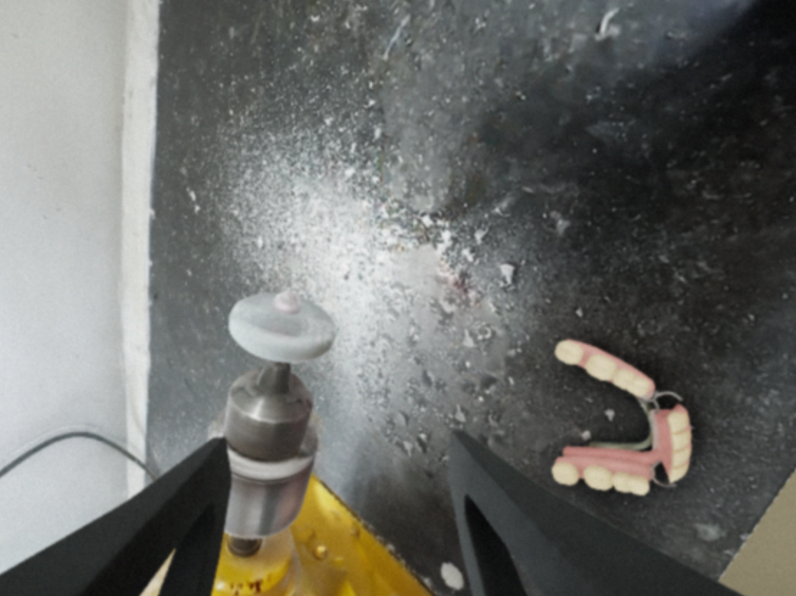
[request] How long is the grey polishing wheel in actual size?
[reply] approx. 33 mm
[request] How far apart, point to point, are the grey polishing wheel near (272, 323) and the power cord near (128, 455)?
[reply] approx. 482 mm
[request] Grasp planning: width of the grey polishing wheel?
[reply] approx. 21 mm
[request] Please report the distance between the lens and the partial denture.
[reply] approx. 154 mm
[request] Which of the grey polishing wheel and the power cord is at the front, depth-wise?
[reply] the grey polishing wheel
